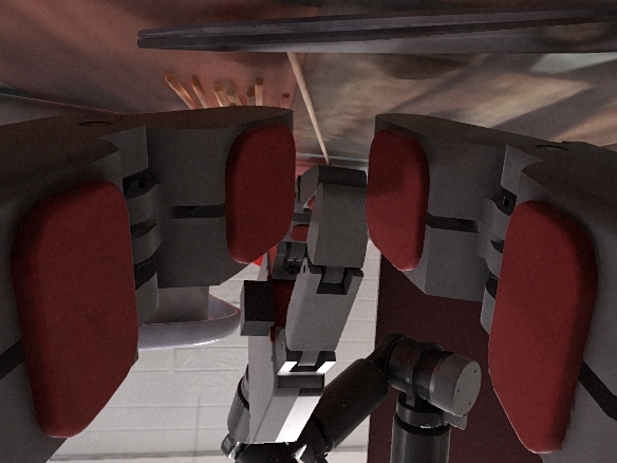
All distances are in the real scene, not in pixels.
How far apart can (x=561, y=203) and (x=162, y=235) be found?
0.08 metres

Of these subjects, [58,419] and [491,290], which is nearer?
[58,419]

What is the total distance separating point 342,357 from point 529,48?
5.956ft

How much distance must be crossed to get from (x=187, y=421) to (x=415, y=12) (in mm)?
1871

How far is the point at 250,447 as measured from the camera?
580 mm

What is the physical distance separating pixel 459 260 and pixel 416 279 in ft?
0.04

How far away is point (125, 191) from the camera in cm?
9.4

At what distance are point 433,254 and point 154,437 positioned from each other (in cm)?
187.1

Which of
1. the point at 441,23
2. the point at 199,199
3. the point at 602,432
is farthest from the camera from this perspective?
the point at 199,199

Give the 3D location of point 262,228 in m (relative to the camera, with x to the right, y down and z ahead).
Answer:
(-0.010, -0.001, 0.118)

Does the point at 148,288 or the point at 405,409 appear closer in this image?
the point at 148,288

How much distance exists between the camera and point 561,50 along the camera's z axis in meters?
0.08

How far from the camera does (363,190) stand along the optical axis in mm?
317

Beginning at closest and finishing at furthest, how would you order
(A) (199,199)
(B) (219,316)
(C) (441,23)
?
(C) (441,23) < (A) (199,199) < (B) (219,316)

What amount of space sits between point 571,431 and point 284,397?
0.35 metres

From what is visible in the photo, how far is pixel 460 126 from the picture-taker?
11.7 centimetres

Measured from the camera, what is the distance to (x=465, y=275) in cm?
10.3

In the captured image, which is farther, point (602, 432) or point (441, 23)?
point (441, 23)

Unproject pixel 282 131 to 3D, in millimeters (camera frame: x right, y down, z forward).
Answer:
(-6, -24, 120)

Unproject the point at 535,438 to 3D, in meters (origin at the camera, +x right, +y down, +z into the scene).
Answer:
(0.028, 0.026, 0.060)

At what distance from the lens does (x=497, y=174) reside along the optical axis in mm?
94

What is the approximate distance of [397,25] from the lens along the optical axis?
83 millimetres

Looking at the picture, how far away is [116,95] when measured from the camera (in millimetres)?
185
